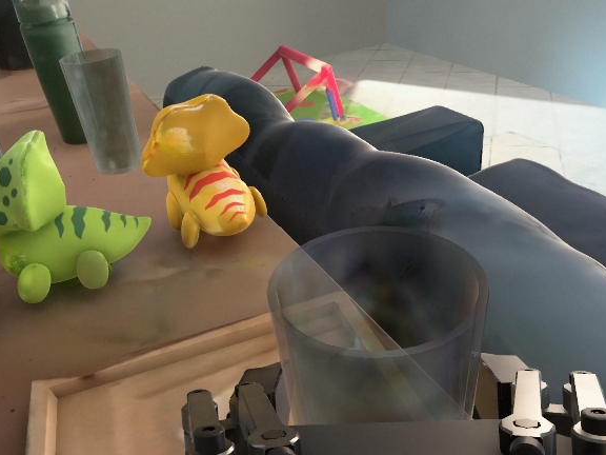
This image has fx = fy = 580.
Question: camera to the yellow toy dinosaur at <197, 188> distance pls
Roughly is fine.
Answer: The yellow toy dinosaur at <197, 188> sits about 0.54 meters away.

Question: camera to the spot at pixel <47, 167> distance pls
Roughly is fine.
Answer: The spot at pixel <47, 167> sits about 0.48 meters away.

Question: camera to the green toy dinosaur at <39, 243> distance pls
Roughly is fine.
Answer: The green toy dinosaur at <39, 243> sits about 0.48 meters away.

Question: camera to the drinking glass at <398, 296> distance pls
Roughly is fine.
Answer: The drinking glass at <398, 296> sits about 0.22 meters away.

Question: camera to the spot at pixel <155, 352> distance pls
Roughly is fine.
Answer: The spot at pixel <155, 352> sits about 0.41 meters away.

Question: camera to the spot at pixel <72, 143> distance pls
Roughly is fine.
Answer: The spot at pixel <72, 143> sits about 0.83 meters away.

